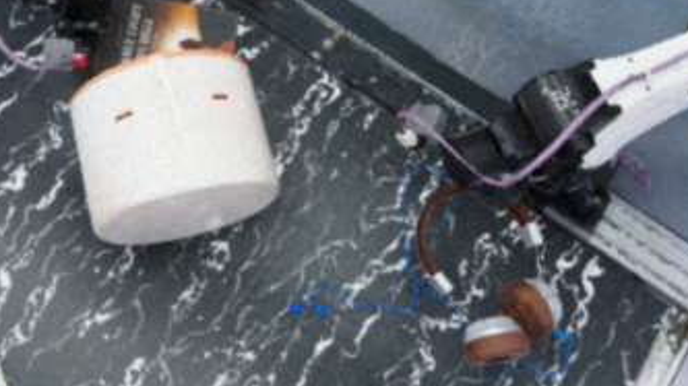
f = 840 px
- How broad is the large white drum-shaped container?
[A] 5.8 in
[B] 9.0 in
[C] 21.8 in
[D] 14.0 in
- B
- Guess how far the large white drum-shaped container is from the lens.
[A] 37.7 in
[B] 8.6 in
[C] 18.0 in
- A
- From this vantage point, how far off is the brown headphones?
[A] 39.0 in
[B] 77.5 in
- A
